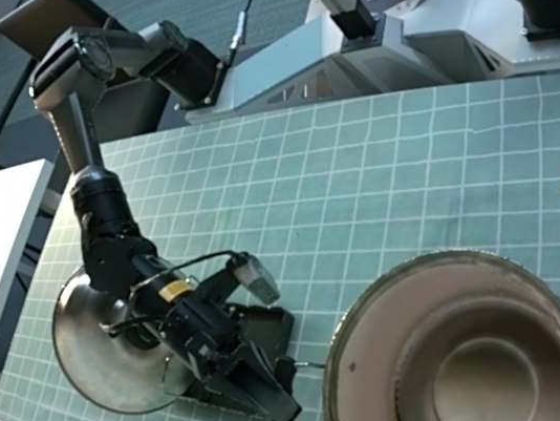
<question>The office chair at (40,26) closer than the pot at (459,364)?</question>
<answer>no</answer>
<question>Is it the case that the spot at pixel (429,54) is closer to the camera than the spot at pixel (107,33)?</question>
<answer>no</answer>
<question>Is the spot at pixel (203,250) in front of the spot at pixel (313,297), as seen from the camera?</question>
<answer>no</answer>
<question>Estimate, in the real 3D scene, the distance from the pot at (459,364) to the office chair at (40,26). In millimeters, please. Just the number.</question>
<answer>1651</answer>
<question>how far apart the spot at pixel (203,250) and the spot at pixel (313,297)
In millimeters, please. Just the number.</question>
<answer>219</answer>
<question>Estimate how far from the lens the spot at pixel (105,103) is. In millimeters, please. Just the number.</question>
<answer>1923</answer>
<question>camera to the spot at pixel (434,76) distance pls
In millimeters, please. Just the number.</question>
<answer>949</answer>
<question>Quick check: how far is the spot at pixel (429,54) from the spot at pixel (434,76), in millimeters? Just the number.</question>
<answer>47</answer>
